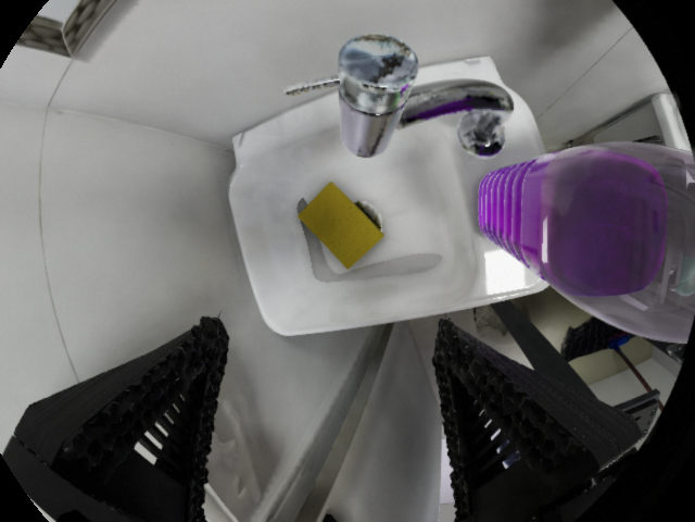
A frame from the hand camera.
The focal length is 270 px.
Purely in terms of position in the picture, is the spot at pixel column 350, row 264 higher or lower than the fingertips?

higher

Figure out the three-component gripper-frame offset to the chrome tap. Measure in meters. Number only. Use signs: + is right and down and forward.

(0.023, -0.093, 0.031)

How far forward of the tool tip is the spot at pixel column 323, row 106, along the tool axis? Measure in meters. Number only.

0.284

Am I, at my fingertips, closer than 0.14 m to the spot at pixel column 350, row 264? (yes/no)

no

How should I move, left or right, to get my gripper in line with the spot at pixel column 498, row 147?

right

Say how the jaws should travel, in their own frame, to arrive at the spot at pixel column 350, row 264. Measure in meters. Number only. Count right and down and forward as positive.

(0.019, 0.130, 0.274)

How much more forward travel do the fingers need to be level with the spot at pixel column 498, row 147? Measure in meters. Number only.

0.201

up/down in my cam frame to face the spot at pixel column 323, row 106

up

